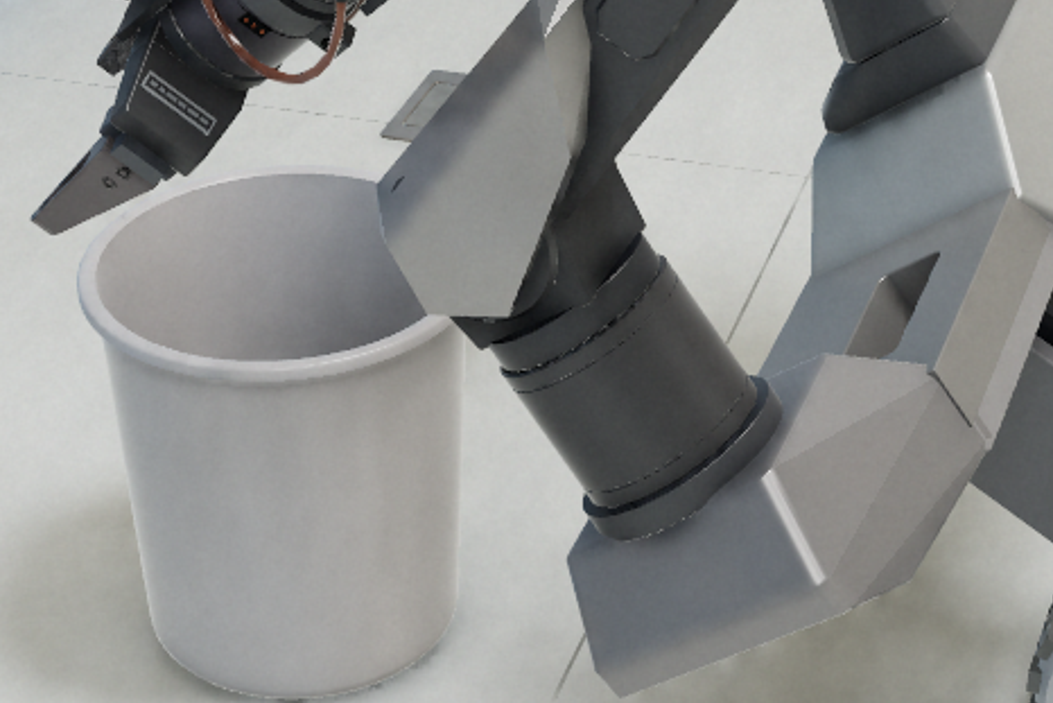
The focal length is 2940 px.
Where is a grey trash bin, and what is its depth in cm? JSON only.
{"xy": [290, 353], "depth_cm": 181.5}
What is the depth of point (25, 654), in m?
1.744
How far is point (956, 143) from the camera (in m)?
1.368
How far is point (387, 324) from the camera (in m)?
1.787
